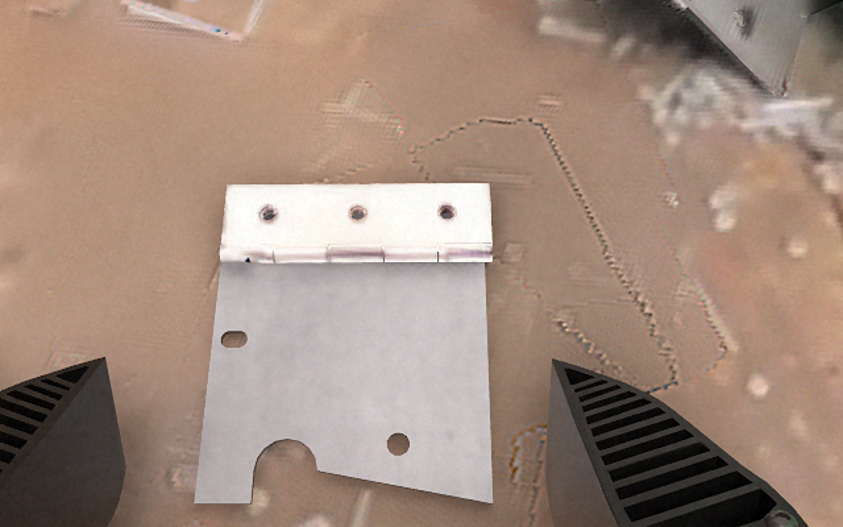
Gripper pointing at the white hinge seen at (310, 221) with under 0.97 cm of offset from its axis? No
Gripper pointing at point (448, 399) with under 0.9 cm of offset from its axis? No
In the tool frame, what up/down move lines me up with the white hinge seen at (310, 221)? 2.1 cm up
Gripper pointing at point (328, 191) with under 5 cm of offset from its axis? Yes
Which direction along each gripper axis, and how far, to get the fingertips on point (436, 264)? 1.9 cm right / 1.3 cm up / 2.8 cm forward
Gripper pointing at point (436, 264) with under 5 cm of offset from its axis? Yes
